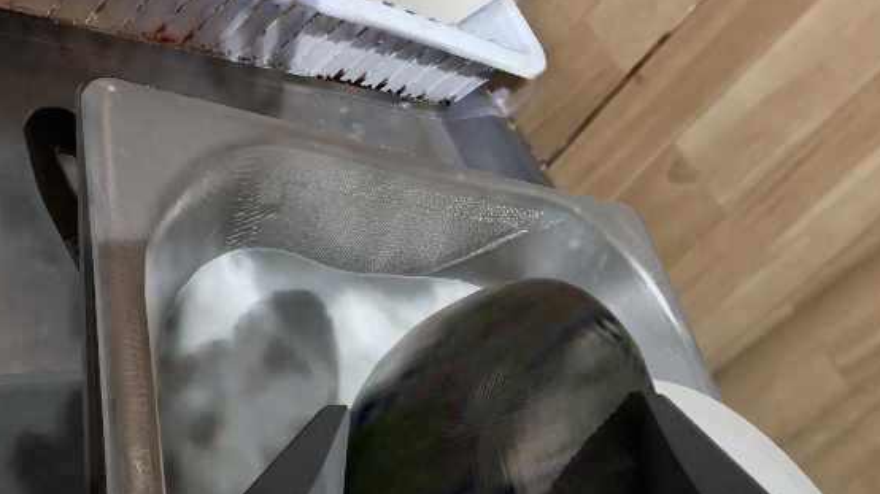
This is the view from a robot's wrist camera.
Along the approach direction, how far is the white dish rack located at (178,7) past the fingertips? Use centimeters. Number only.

37.2

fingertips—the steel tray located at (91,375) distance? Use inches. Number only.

5.6

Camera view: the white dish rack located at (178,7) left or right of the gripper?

left

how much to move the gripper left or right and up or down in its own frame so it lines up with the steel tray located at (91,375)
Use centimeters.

left 9.5; down 6.2

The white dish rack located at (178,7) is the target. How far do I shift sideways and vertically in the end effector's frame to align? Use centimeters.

left 15.9; down 5.4

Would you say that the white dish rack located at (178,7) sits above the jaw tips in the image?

yes

